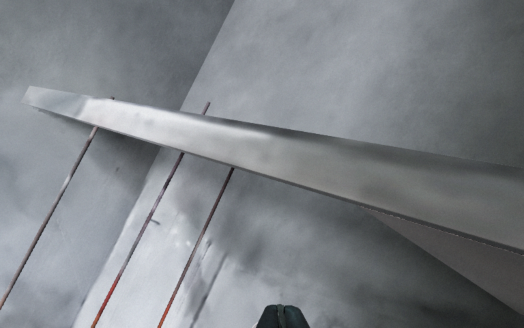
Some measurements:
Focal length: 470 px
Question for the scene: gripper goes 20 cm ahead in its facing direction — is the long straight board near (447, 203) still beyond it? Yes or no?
Yes.

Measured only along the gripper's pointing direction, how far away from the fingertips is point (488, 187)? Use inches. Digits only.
11

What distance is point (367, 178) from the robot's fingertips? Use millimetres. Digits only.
386

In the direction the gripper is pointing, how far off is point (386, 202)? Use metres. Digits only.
0.31

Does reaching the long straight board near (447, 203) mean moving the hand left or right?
right

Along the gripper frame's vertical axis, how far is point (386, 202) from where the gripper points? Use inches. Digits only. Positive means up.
-6

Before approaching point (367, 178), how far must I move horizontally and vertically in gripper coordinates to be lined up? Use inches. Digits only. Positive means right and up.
(4, -5)

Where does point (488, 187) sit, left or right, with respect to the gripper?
right

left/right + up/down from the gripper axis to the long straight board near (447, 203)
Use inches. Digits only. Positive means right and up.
(6, -5)

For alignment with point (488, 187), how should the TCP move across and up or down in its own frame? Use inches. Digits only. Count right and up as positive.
(7, -4)

